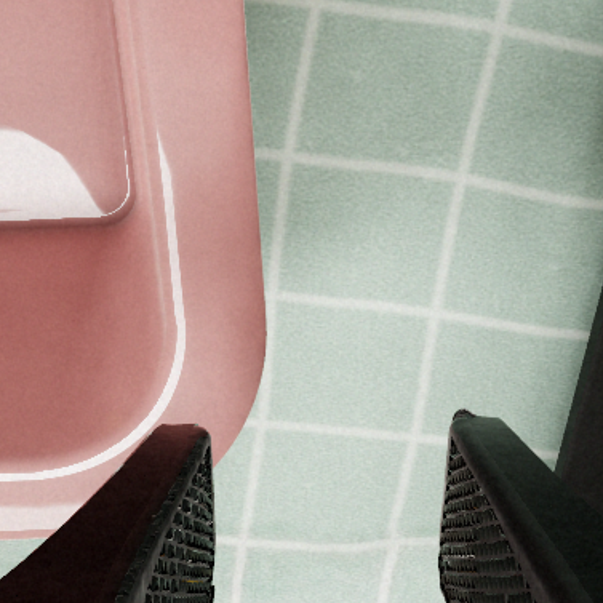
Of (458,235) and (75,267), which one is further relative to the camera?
(458,235)

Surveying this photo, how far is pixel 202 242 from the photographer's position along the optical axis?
0.111 m

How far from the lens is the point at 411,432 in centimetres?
21.6

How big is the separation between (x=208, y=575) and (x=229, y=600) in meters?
0.152

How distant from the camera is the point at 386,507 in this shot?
225 millimetres

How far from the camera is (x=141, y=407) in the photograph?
4.78 inches

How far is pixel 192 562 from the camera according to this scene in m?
0.089

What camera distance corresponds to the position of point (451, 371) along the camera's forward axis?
0.210m

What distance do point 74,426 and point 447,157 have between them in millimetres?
115

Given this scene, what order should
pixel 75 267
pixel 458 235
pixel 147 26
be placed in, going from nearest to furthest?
1. pixel 147 26
2. pixel 75 267
3. pixel 458 235

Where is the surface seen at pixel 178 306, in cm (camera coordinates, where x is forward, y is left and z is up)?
(11.4, 1.9, -0.1)

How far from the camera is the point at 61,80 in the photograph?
179 millimetres

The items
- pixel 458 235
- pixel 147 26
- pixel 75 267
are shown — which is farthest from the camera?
pixel 458 235

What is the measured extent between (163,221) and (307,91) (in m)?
0.087

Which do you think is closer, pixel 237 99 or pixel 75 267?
pixel 237 99

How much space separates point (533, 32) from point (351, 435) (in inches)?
4.75

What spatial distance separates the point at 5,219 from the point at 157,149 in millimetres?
103

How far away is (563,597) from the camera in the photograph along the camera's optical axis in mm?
61

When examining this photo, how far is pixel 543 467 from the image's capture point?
8.3 centimetres

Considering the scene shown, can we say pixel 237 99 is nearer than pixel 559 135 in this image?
Yes

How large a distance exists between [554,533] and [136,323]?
94 mm

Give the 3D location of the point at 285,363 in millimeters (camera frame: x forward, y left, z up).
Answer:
(209, 5, -18)

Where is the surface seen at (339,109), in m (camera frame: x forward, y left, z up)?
(0.185, -0.010, 0.049)
